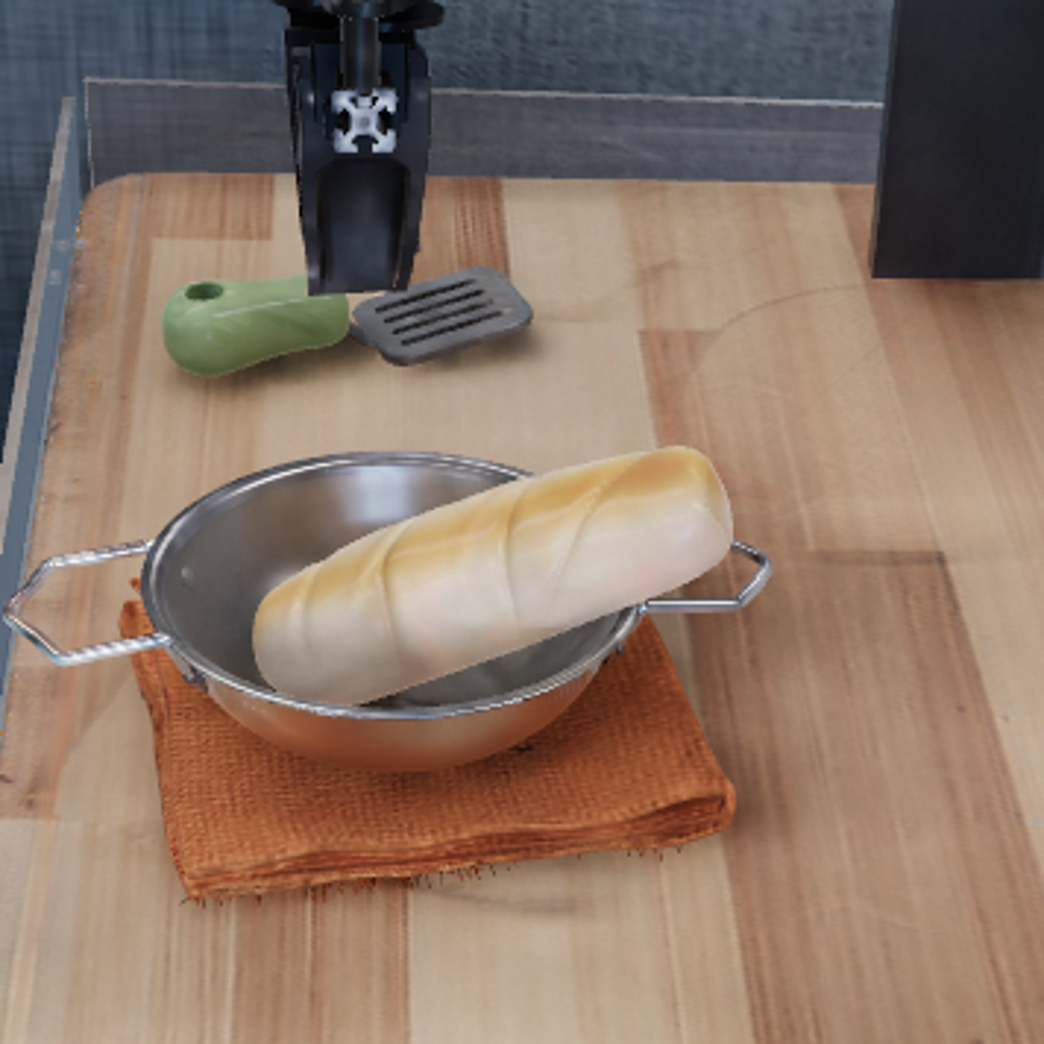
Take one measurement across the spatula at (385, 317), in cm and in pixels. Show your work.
True size ≈ 9.0 cm
Edge pixels: (161, 331), (533, 309)
Size in pixels = √((533 − 161)² + (331 − 309)²) = 373 px
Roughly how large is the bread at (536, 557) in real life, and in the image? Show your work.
True size ≈ 9.6 cm
Edge pixels: (255, 656), (724, 492)
Size in pixels = √((724 − 255)² + (656 − 492)²) = 497 px
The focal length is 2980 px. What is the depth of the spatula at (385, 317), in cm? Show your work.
Distance from the camera = focal length × true size ÷ size in pixels = 2980 × 9.0 ÷ 373 = 71.9 cm
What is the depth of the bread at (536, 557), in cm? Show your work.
Distance from the camera = focal length × true size ÷ size in pixels = 2980 × 9.6 ÷ 497 = 57.6 cm
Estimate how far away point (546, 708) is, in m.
0.552
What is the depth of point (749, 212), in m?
0.793
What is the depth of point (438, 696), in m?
0.587
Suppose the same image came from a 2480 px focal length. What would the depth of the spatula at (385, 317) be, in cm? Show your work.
Distance from the camera = focal length × true size ÷ size in pixels = 2480 × 9.0 ÷ 373 = 59.8 cm
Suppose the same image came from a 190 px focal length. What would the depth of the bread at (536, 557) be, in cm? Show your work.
Distance from the camera = focal length × true size ÷ size in pixels = 190 × 9.6 ÷ 497 = 3.7 cm
